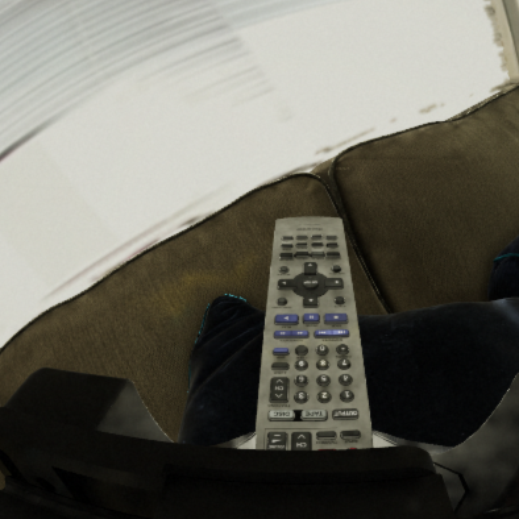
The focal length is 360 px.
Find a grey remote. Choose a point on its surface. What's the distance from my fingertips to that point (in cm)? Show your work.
Where the fingertips would meet: at (311, 440), depth ≈ 14.3 cm
Grey remote: at (326, 406), depth ≈ 14.6 cm
Ahead = object depth − fingertip depth = 14.6 − 14.3 = 0.3 cm
Right of the fingertips ≈ 0.6 cm
Down from the fingertips ≈ -1.5 cm
Straight-line distance = √(ahead² + right² + down²) = √(0.3² + 0.6² + (-1.5)²) = 1.6 cm
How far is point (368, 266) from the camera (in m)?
0.511
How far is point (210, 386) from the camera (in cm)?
29.7
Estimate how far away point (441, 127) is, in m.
0.544
